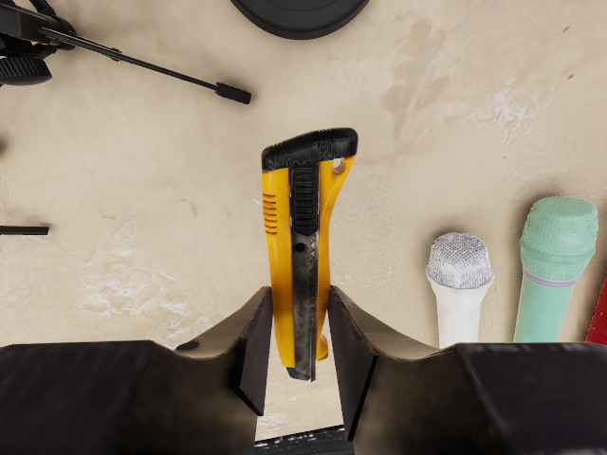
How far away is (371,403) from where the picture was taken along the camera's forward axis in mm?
76

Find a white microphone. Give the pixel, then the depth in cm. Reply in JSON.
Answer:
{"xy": [463, 316], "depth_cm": 23.5}

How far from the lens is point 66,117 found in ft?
0.638

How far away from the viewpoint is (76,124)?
19.7 centimetres

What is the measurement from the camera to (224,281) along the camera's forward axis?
10.15 inches

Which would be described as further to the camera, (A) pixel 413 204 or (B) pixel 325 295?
(A) pixel 413 204

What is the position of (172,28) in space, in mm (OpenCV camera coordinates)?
(-85, -128, 175)

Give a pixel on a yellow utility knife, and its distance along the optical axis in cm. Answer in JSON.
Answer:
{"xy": [289, 253], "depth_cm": 12.7}

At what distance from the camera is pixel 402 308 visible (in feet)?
0.918

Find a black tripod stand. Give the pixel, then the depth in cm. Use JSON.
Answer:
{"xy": [54, 32], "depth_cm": 13.0}

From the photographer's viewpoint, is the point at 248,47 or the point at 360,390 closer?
the point at 360,390

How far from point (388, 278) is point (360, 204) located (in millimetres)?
83

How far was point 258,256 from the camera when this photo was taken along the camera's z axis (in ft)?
0.813

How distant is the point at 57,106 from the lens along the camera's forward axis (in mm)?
191

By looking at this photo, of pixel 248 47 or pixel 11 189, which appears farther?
pixel 11 189

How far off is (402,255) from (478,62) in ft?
0.518

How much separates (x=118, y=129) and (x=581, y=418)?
254mm

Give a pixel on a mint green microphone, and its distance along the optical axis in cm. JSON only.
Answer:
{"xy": [545, 297], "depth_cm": 23.6}

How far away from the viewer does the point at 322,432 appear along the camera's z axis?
36.0 centimetres

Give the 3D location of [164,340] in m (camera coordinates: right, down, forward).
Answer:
(-0.146, 0.119, 0.286)

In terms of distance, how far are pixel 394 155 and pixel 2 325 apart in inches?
15.96
